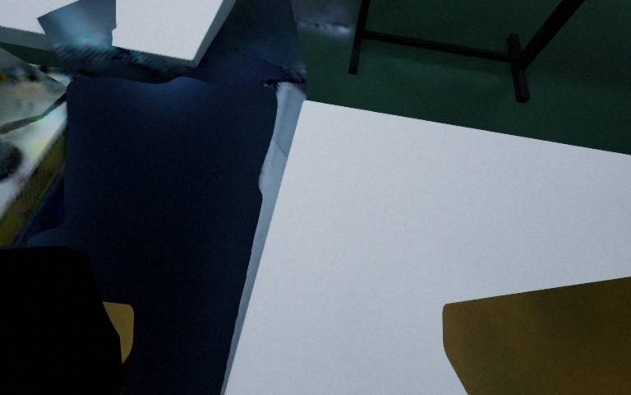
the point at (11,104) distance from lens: 17.5 in.
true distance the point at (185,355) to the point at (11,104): 18.4 in.
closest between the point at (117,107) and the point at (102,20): The point at (117,107).
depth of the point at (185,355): 12.1 in.
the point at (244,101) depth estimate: 19.0 in.
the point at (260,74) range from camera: 22.5 in.
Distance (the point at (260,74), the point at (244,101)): 4.7 in.
